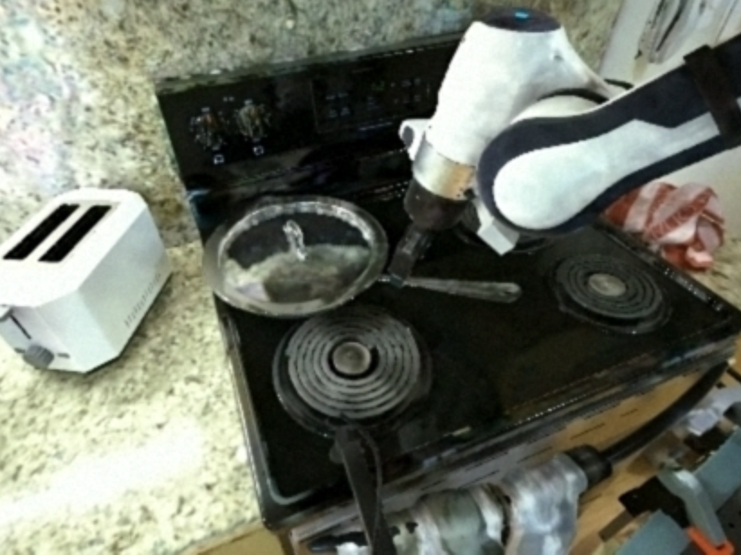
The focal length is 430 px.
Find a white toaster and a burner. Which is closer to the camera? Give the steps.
White toaster: pixel (56, 298), depth ≈ 58.5 cm
Burner: pixel (350, 327), depth ≈ 65.8 cm
Depths: 58.5 < 65.8
Closer to the camera: white toaster
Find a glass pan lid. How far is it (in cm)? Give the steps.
Location: (274, 247)
Endpoints: (204, 254), (387, 254)
Size in the image = 387 - 204 = 183 px
True size ≈ 30.9 cm
Depth = focal length · true size / size in the image = 430 · 30.9 / 183 = 72.6 cm
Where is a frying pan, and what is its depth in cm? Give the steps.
Location: (503, 296)
Endpoints: (411, 286), (520, 293)
Size in the image = √((520 - 411)² + (293 - 286)²) = 109 px
True size ≈ 14.9 cm
Depth = focal length · true size / size in the image = 430 · 14.9 / 109 = 58.8 cm
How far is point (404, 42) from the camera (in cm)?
84.3
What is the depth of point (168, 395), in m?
0.664
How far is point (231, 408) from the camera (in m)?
0.642
